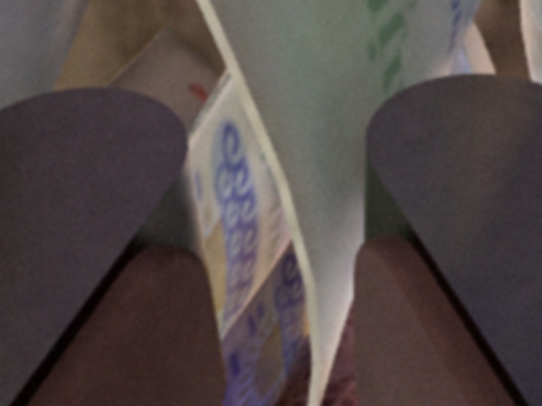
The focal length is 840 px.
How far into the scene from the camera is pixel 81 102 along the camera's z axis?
0.078m

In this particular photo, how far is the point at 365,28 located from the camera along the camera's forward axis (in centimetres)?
9.3

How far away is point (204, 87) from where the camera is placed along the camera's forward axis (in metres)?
0.278

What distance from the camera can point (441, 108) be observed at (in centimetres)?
7.4

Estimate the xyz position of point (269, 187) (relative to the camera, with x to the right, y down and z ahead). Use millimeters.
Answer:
(0, -4, 213)

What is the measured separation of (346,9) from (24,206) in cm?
4.0

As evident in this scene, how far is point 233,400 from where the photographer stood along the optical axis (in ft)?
0.800

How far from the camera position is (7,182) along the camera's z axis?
0.229ft

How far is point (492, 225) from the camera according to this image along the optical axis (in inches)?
2.45

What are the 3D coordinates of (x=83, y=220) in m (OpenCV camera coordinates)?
(-0.014, 0.001, 0.066)

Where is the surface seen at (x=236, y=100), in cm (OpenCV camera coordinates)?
(-0.8, -2.4, 19.6)

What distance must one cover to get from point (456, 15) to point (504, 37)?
0.129 meters

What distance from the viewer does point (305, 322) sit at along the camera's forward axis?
29.1 centimetres

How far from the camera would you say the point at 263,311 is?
0.254 m
